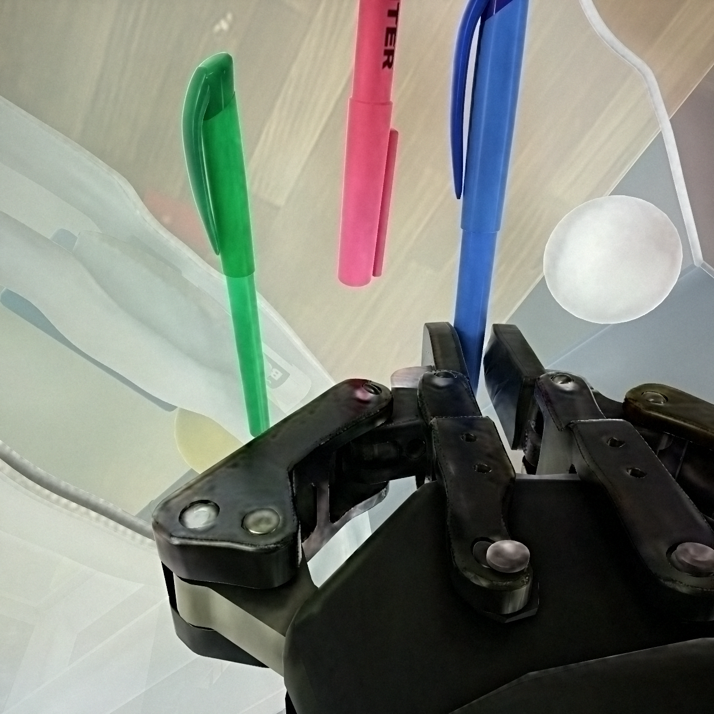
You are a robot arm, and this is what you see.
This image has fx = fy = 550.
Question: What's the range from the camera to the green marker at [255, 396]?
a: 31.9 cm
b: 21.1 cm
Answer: b

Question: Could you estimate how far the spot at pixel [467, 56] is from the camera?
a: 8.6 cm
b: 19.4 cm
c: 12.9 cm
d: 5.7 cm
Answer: c

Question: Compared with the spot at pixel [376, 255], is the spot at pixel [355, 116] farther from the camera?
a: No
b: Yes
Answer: a

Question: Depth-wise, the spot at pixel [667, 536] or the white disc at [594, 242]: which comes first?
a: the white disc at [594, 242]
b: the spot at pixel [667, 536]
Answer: b

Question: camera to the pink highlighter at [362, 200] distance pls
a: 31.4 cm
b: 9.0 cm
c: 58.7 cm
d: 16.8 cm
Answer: d

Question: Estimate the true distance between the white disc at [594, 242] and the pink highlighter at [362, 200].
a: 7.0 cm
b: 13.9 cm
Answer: a

